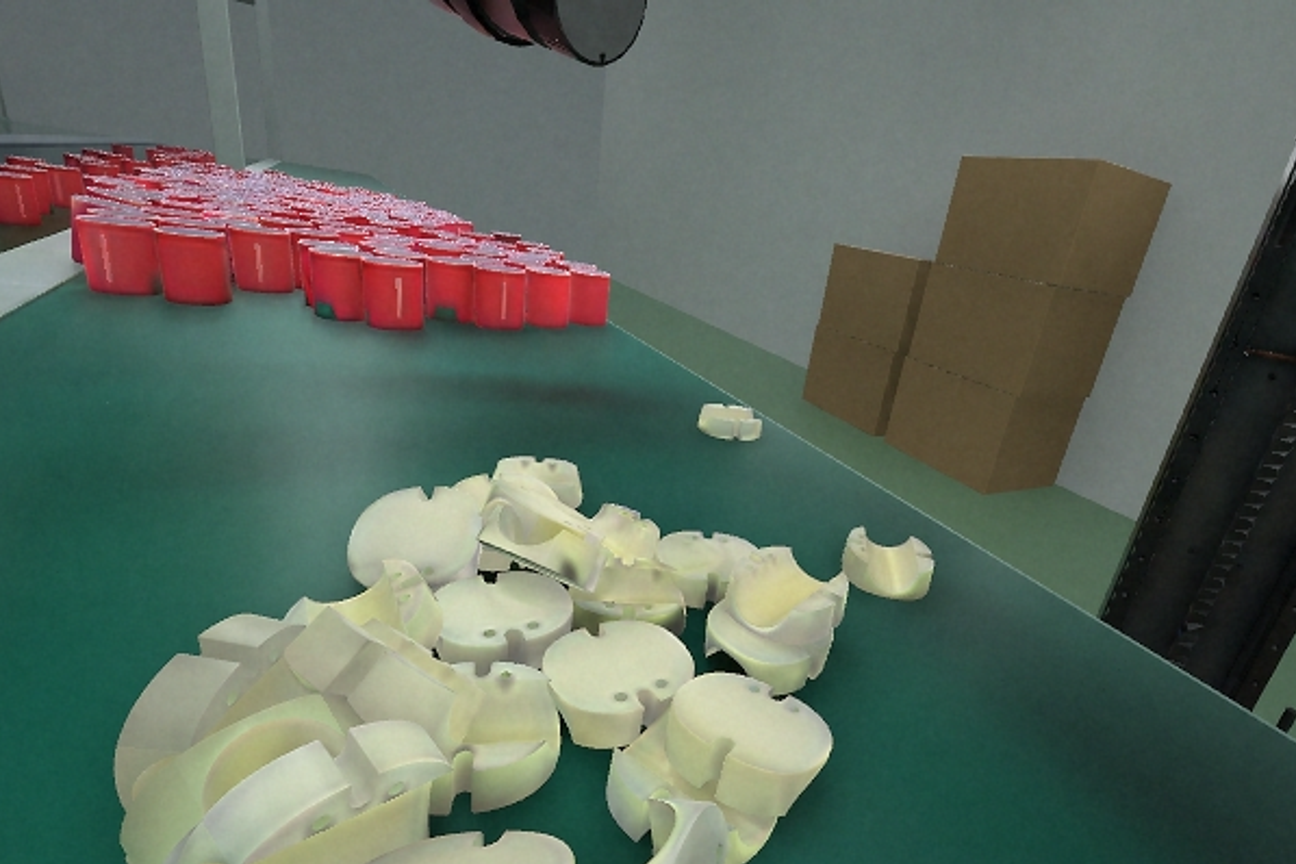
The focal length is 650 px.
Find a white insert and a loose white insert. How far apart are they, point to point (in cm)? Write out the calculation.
White insert: at (378, 693), depth ≈ 8.6 cm
Loose white insert: at (741, 730), depth ≈ 10.7 cm
Gap across the image ≈ 5.0 cm
Depth gap = 10.7 − 8.6 = 2.1 cm
Straight-line distance = √(gap across the image² + depth gap²) = √(5.0² + 2.1²) = 5.4 cm
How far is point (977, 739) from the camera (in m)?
0.131
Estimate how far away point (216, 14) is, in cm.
110.2
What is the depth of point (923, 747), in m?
0.126
